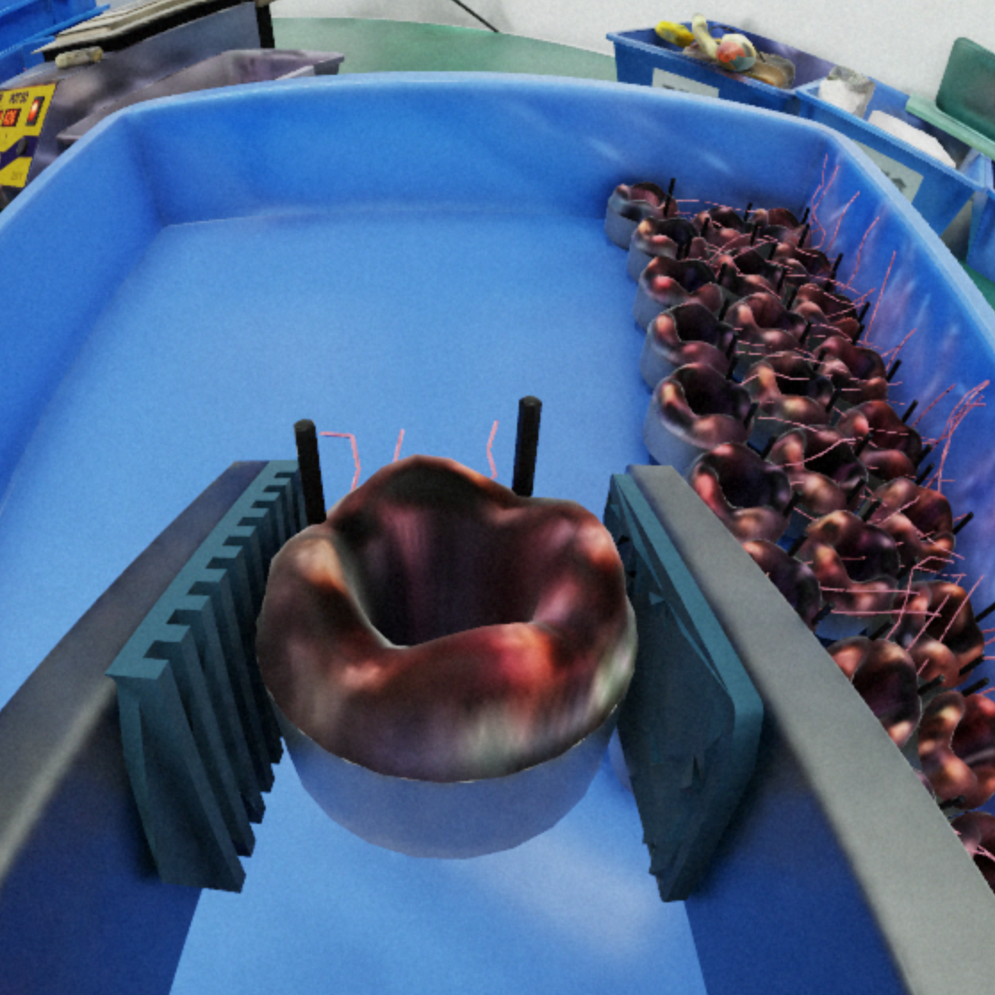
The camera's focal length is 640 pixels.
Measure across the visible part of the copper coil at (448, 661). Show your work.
Physical size: about 3.8 cm
Edges: (427, 454), (469, 857)
Apparent size = sqrt((469 - 427)^2 + (857 - 454)^2) = 405 px
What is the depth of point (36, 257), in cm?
20.0
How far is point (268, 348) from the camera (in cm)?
23.8
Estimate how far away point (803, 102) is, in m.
0.311
